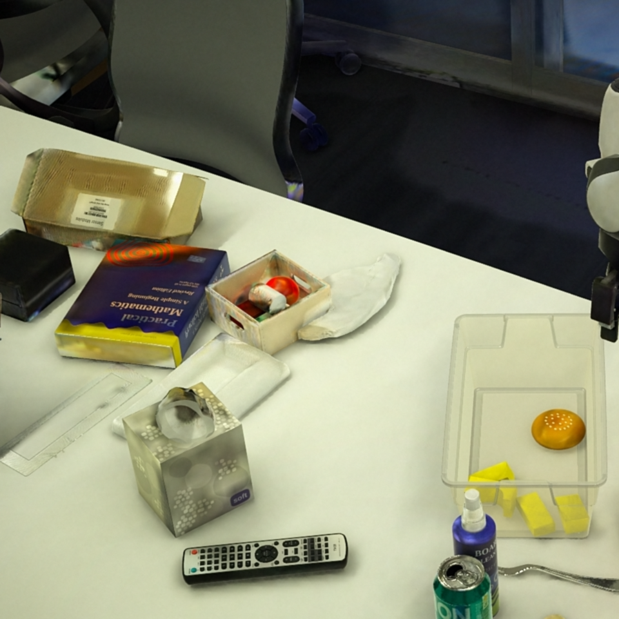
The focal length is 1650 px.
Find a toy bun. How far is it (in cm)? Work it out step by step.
Location: (563, 436)
Opposite edges: (531, 429), (586, 429)
Apparent size = 586 - 531 = 55 px
Real size: about 7.2 cm
Distance from the camera = focal length * real size / apparent size = 1650 * 7.2 / 55 = 216.0 cm
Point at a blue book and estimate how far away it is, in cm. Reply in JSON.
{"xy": [158, 321], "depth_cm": 238.3}
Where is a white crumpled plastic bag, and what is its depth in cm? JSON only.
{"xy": [367, 296], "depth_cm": 243.4}
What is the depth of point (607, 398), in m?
2.254
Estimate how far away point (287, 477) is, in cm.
217.2
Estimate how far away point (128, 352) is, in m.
2.365
